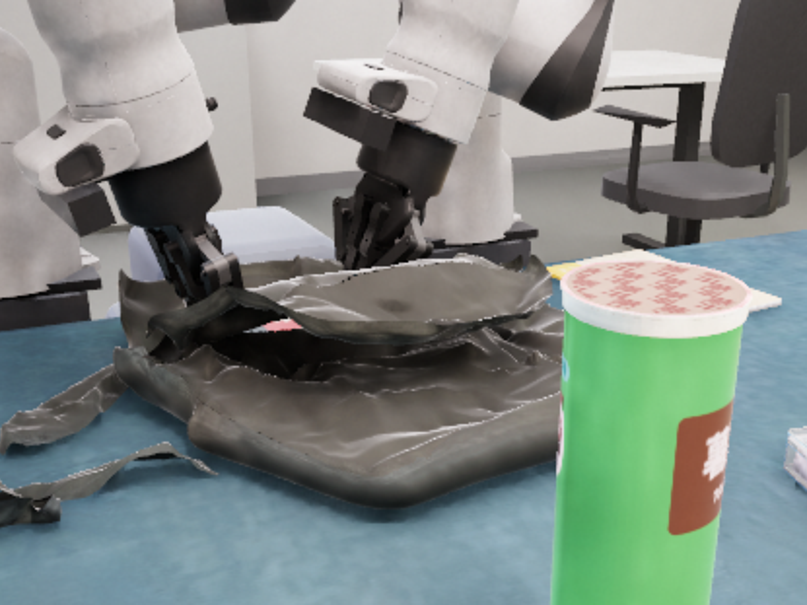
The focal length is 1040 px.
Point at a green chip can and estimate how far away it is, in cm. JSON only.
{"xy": [652, 602], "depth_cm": 39.8}
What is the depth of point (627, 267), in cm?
40.7
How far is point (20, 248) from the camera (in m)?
0.98
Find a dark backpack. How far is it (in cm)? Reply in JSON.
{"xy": [421, 427], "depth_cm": 68.2}
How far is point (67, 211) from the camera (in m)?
0.68
